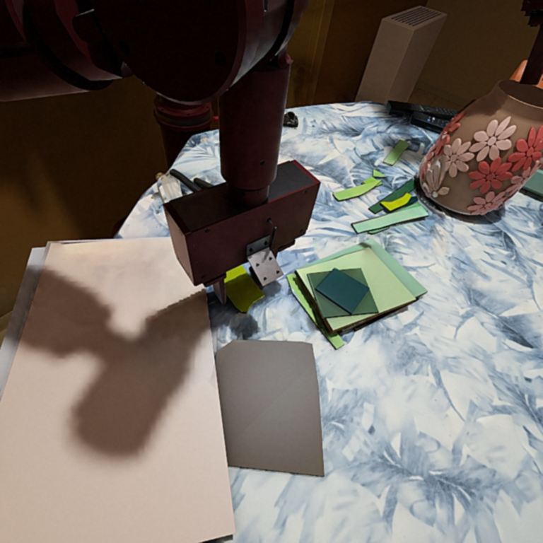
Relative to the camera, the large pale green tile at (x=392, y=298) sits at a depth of 15.4 inches.
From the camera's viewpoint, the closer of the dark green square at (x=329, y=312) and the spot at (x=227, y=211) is the spot at (x=227, y=211).
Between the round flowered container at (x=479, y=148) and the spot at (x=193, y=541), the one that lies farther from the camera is the round flowered container at (x=479, y=148).
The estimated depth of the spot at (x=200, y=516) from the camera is 9.7 inches.
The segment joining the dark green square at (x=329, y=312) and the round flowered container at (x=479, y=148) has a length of 14.2 inches.
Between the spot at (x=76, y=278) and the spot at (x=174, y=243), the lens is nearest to the spot at (x=174, y=243).
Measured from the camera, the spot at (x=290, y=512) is 10.4 inches away.
